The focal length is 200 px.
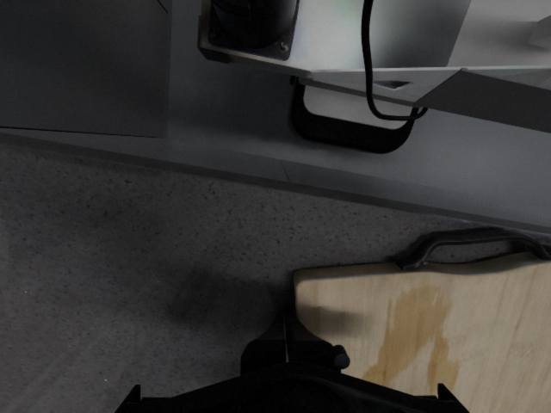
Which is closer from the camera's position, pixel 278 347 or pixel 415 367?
pixel 278 347

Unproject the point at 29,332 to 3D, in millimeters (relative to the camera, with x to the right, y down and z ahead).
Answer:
(-221, 114, 182)

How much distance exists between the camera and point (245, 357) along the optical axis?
4.27 inches

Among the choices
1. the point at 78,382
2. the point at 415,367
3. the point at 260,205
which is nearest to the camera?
the point at 260,205

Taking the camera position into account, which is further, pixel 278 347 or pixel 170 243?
pixel 170 243

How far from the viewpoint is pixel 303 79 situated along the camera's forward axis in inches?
23.37

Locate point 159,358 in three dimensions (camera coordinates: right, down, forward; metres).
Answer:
(-0.111, 0.145, 0.193)

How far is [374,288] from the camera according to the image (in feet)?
0.493

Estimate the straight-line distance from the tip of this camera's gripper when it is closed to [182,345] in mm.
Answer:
99

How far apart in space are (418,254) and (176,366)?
24.1 cm

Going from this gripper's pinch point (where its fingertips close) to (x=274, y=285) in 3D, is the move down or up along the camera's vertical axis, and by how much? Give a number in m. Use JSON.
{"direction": "up", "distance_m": 0.035}

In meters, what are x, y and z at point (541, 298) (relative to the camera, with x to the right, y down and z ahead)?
(0.203, 0.070, 0.154)

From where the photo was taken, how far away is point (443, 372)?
176mm

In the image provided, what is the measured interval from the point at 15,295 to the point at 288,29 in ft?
1.114

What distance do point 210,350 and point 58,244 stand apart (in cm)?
15.5

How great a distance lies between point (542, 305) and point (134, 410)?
0.279m

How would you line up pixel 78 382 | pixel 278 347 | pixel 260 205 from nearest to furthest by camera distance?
pixel 278 347
pixel 260 205
pixel 78 382

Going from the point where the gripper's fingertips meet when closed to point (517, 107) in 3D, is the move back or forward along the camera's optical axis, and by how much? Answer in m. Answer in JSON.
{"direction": "forward", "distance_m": 0.031}

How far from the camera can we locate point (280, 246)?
0.524ft

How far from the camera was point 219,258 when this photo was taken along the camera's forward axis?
162 mm

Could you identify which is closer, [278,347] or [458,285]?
[278,347]

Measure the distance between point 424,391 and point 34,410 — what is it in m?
0.392

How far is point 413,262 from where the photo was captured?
0.148 meters

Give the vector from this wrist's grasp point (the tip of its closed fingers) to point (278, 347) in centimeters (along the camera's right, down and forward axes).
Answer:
(-0.6, -2.5, -6.9)

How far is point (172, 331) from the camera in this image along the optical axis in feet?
0.602

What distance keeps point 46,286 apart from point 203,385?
0.169 m

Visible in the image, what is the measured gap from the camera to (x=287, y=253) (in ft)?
0.530
